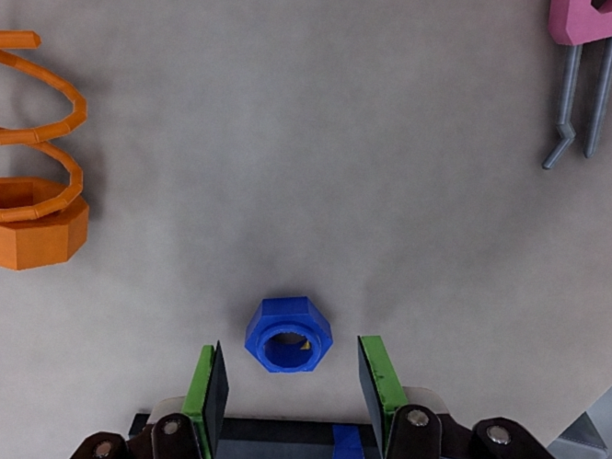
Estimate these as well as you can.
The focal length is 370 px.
the nut at (271, 313) z distance from camera (centimetres) = 15.5
depth at the orange coil spring ring at (47, 221) (centimetres) = 11.0
nearest to cam (point (123, 20)|point (340, 304)) = point (123, 20)
depth to point (536, 88) (centimetres) = 13.3
farther from camera (point (425, 341) vs point (146, 97)) = point (425, 341)
the orange coil spring ring at (47, 221)–the nut at (271, 313) distance (centimetres) = 9.1
